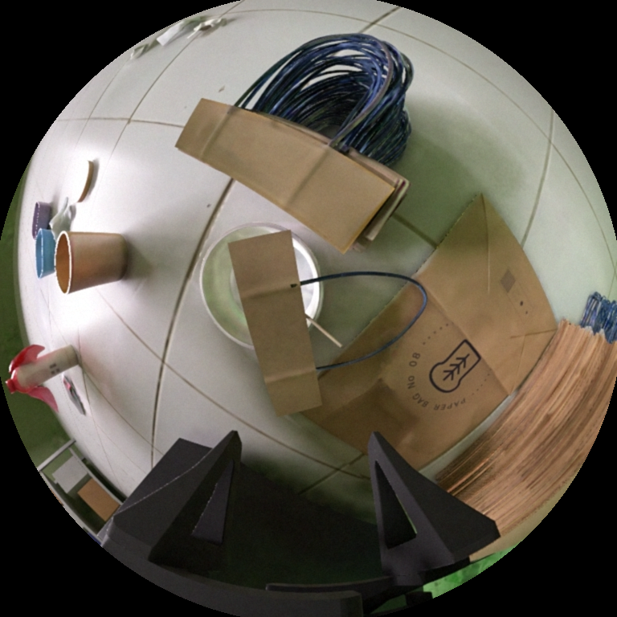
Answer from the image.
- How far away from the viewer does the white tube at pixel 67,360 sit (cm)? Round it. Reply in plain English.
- Measured from the camera, the white tube at pixel 67,360 is 31 cm away.
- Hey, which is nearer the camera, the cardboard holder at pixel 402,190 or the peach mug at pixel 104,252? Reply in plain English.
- Looking at the cardboard holder at pixel 402,190 and the peach mug at pixel 104,252, what sits nearer the lens is the cardboard holder.
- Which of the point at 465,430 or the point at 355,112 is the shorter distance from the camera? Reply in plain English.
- Between the point at 465,430 and the point at 355,112, the lens is nearest to the point at 355,112.
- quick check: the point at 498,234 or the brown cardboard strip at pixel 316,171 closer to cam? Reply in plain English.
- In the comparison between the point at 498,234 and the brown cardboard strip at pixel 316,171, the closer to the camera is the brown cardboard strip at pixel 316,171.
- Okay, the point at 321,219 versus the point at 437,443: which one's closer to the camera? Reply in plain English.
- Looking at the point at 321,219 and the point at 437,443, what sits nearer the lens is the point at 321,219.
